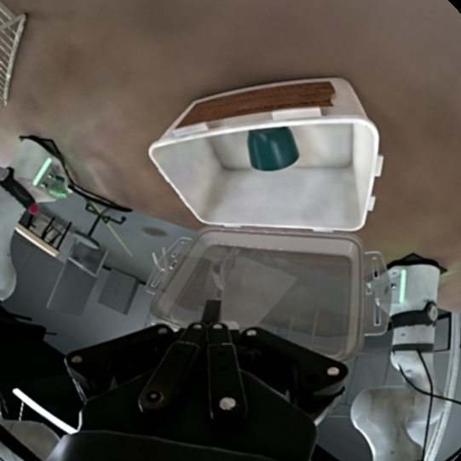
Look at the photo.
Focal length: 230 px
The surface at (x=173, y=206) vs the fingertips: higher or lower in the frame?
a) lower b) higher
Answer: b) higher
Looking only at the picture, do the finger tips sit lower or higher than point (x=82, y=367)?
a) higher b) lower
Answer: a) higher
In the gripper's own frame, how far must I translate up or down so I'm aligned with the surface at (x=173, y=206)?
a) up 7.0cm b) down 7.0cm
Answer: a) up 7.0cm
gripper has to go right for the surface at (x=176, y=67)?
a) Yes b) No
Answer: b) No
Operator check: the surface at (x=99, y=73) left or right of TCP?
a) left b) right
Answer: a) left
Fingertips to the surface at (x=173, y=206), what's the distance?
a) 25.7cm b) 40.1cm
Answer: b) 40.1cm
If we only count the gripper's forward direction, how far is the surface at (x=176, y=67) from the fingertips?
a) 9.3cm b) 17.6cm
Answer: a) 9.3cm
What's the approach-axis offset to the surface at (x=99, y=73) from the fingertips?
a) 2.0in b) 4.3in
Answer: b) 4.3in
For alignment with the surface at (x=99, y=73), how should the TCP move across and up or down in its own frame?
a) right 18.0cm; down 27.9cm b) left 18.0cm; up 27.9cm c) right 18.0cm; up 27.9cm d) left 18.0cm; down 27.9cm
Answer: b) left 18.0cm; up 27.9cm
